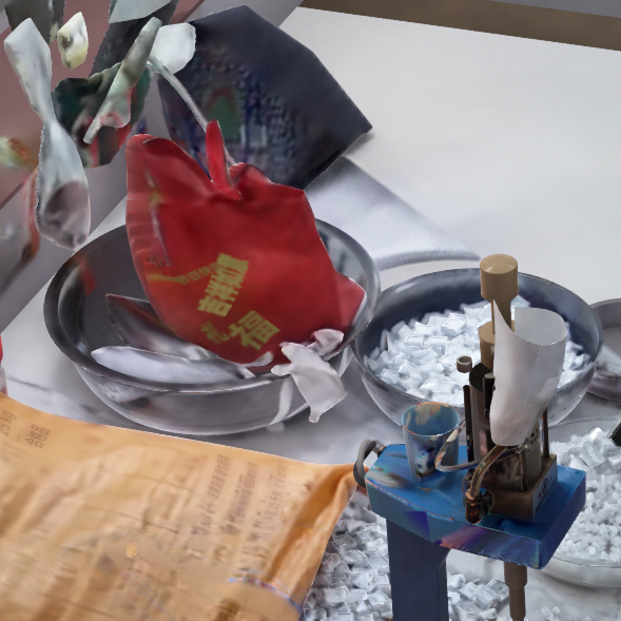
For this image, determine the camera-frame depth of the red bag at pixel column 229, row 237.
around 2.63 m

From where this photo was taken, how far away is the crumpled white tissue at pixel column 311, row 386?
around 2.62 m

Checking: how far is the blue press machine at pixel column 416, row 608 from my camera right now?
around 2.23 m

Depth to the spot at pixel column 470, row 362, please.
around 2.01 m

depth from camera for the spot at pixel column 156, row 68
around 2.76 m

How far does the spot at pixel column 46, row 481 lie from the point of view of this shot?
around 2.45 m

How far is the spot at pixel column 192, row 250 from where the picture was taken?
around 2.63 m

